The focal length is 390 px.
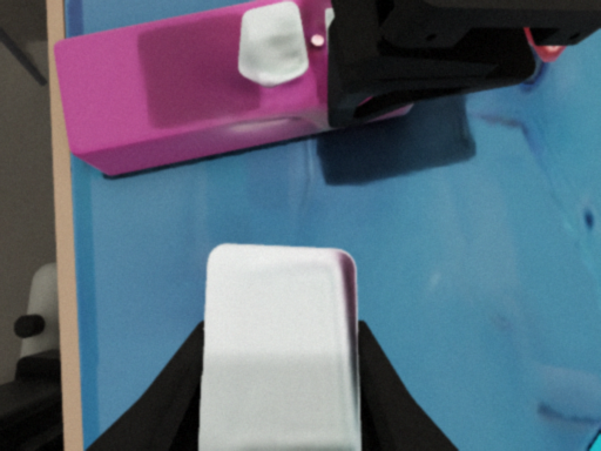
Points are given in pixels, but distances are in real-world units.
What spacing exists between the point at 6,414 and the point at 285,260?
544 millimetres

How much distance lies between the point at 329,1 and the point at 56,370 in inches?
27.29

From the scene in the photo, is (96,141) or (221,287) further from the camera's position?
(96,141)

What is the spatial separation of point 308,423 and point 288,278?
0.126 feet

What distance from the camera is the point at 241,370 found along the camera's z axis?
105 millimetres

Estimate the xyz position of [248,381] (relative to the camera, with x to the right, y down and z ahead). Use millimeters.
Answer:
(-14, 42, 105)

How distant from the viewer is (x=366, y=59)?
0.095 m

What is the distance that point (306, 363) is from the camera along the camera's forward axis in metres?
0.105

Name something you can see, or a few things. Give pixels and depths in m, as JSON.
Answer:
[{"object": "magenta power strip", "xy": [163, 95], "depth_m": 0.163}, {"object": "white charger", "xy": [262, 382], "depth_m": 0.105}]

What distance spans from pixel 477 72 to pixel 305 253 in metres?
0.072

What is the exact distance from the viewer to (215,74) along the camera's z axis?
0.164 meters

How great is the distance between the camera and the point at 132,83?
16.3 cm

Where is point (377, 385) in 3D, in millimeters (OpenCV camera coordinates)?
(18, 36, 88)

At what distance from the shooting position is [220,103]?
6.39 inches

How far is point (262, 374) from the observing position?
4.14 inches

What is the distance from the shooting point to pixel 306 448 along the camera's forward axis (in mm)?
101

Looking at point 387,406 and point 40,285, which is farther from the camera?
point 40,285

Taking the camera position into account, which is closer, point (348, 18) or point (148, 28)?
point (348, 18)
